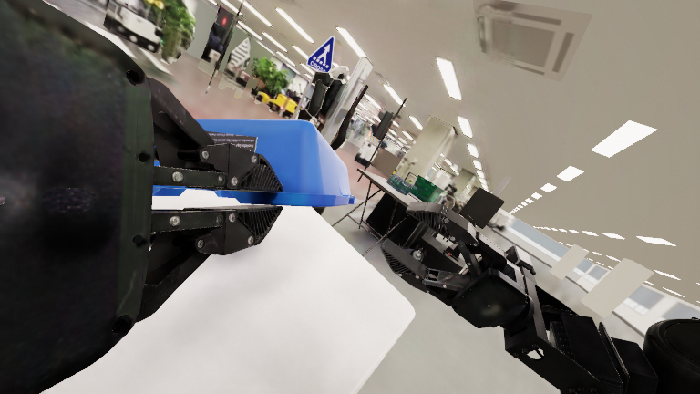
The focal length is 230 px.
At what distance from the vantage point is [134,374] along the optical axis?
0.206 meters

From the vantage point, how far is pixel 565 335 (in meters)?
0.267

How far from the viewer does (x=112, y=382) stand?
0.639 feet

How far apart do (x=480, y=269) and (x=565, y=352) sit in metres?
0.109

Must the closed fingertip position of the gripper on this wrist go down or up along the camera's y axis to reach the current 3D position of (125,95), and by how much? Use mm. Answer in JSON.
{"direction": "up", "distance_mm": 28}

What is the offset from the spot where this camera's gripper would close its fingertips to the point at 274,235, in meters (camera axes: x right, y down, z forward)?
(-0.098, 0.084, 0.321)

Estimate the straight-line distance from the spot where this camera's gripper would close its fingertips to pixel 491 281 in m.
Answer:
0.254

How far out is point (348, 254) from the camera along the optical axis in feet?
2.049

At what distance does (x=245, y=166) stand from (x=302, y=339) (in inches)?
11.31

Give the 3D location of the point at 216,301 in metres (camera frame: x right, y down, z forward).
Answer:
(-0.176, 0.137, 0.307)

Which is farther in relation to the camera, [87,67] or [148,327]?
[148,327]

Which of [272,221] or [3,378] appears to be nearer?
[3,378]

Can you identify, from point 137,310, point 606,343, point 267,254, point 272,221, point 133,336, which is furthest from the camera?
point 267,254

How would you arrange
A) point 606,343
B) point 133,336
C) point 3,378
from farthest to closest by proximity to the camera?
point 606,343 > point 133,336 > point 3,378

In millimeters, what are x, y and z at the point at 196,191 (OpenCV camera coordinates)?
(-330, -13, 501)

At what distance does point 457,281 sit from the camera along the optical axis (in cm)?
30.6

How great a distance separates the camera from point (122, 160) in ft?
0.199

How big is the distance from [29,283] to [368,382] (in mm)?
1538

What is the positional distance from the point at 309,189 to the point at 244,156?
0.228ft

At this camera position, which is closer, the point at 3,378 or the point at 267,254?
the point at 3,378

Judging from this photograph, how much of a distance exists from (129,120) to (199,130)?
49mm

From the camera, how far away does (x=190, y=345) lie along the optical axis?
0.248 m

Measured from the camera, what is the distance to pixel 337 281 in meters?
0.490

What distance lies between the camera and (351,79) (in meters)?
1.863

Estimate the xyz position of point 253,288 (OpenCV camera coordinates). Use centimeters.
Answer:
(-14.7, 14.0, 35.7)

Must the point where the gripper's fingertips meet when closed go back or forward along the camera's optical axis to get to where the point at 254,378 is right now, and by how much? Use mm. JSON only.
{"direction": "forward", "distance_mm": 62}

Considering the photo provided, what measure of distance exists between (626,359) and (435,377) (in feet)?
5.505
